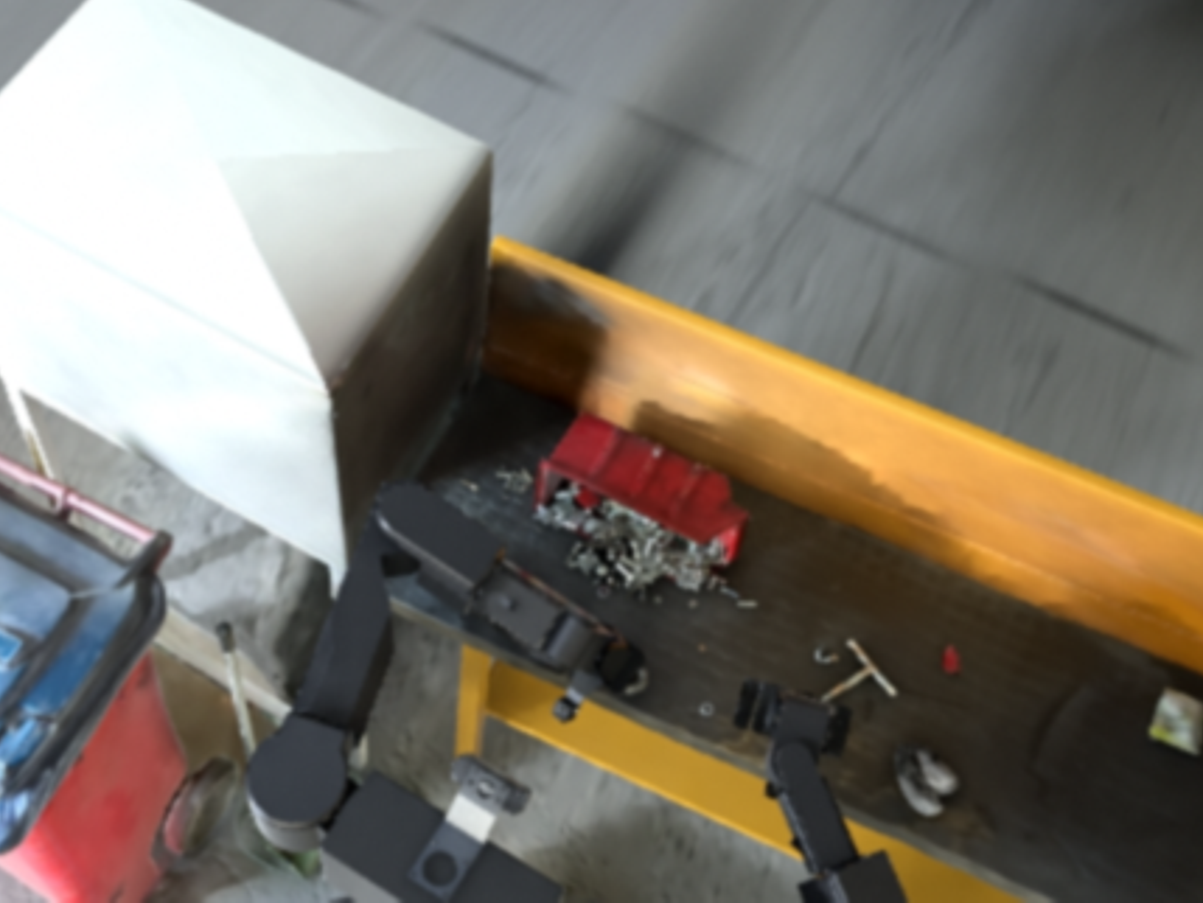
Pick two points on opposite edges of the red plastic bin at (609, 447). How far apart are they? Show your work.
Physical size ≈ 30.2 cm
Opposite edges: (552, 456), (748, 529)
Size in the image = √((748 - 552)² + (529 - 456)²) = 209 px
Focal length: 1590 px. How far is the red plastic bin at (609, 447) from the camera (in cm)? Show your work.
Distance = focal length × physical size / size in the image = 1590 × 30.2 / 209 = 229.8 cm
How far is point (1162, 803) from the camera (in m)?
2.218
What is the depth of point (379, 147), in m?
2.350
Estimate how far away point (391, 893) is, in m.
1.762
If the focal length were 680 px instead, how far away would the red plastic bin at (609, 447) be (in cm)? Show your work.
Distance = focal length × physical size / size in the image = 680 × 30.2 / 209 = 98.3 cm
